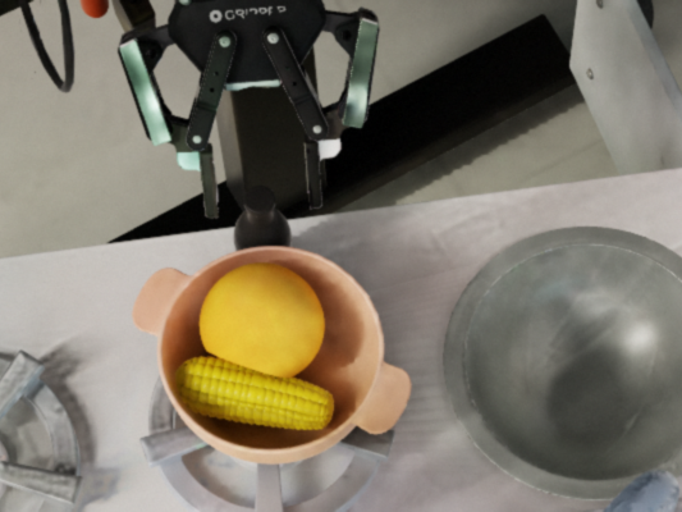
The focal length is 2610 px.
> Find the distance between the sink basin at (561, 407) and the camera. (in m) A rough figure will do. Leave out the unit.
1.5
> Find the distance between the corn cob at (261, 400) and the camera. (in m) A rough figure will do. Leave out the unit.
1.4
> Find the distance between the round fruit at (250, 323) and the camera. (in m) A rough figure will do. Leave out the unit.
1.4
> Find the distance between the point at (561, 435) and the camera. (in m) A rough figure will do. Leave out the unit.
1.5
